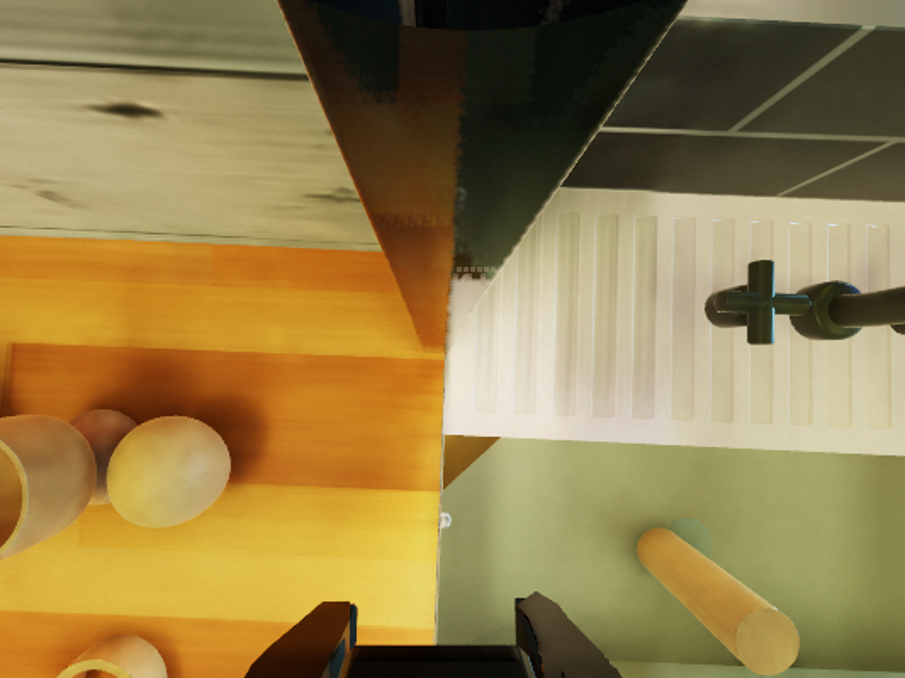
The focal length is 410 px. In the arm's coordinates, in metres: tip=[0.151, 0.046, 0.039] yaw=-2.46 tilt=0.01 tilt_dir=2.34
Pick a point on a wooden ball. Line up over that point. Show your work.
Wooden ball: at (172, 483)
Going straight down, the gripper lands at: (433, 535)
Gap right in the image ≈ -0.093 m
Gap up in the image ≈ 0.036 m
Image right, in the arm's axes = (cos(yaw), sin(yaw)) = (cos(-2.46), sin(-2.46)) = (-0.777, -0.630)
Image up, in the arm's axes = (-sin(yaw), cos(yaw)) = (0.630, -0.777)
Move = gap right × image right + gap up × image up = -0.093 × (-0.777, -0.630) + 0.036 × (0.630, -0.777) = (0.095, 0.031) m
Target = tip + move = (0.151, 0.046) + (0.095, 0.031) = (0.246, 0.077) m
Distance to move = √(0.095² + 0.031²) = 0.100 m
Lined up before the move (within 0.02 m)? 0.100 ≥ 0.02, so no
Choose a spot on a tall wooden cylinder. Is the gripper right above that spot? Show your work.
Tall wooden cylinder: at (759, 629)
Going straight down, the gripper lands at: (433, 535)
Gap right in the image ≈ 0.148 m
Gap up in the image ≈ -0.043 m
Image right, in the arm's axes = (cos(yaw), sin(yaw)) = (cos(-2.46), sin(-2.46)) = (-0.777, -0.630)
Image up, in the arm's axes = (-sin(yaw), cos(yaw)) = (0.630, -0.777)
Move = gap right × image right + gap up × image up = 0.148 × (-0.777, -0.630) + (-0.043) × (0.630, -0.777) = (-0.142, -0.060) m
Target = tip + move = (0.151, 0.046) + (-0.142, -0.060) = (0.009, -0.014) m
Distance to move = √((-0.142)² + (-0.060)²) = 0.154 m
Lined up (within 0.02 m)? 0.154 ≥ 0.02, so no
